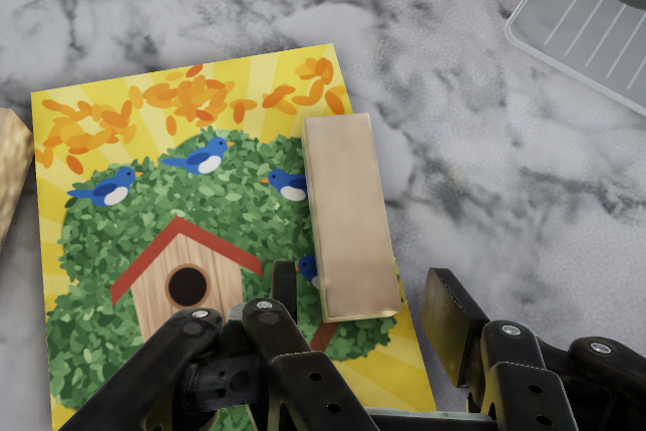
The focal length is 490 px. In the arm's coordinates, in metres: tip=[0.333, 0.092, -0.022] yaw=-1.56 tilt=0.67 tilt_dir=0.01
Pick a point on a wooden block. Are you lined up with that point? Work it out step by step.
Wooden block: pixel (327, 140)
Spot straight below the gripper: (351, 290)
Gap right in the image ≈ -0.011 m
Gap up in the image ≈ 0.053 m
Image right, in the arm's axes = (cos(yaw), sin(yaw)) = (cos(-1.56), sin(-1.56)) = (0.011, -1.000)
Image up, in the arm's axes = (-sin(yaw), cos(yaw)) = (1.000, 0.011)
Move = gap right × image right + gap up × image up = -0.011 × (0.011, -1.000) + 0.053 × (1.000, 0.011) = (0.053, 0.012) m
Goal = tip + move = (0.333, 0.092) + (0.053, 0.012) = (0.386, 0.104) m
Length of the move = √(0.053² + 0.012²) = 0.054 m
Lined up (within 0.02 m)? 0.054 ≥ 0.02, so no
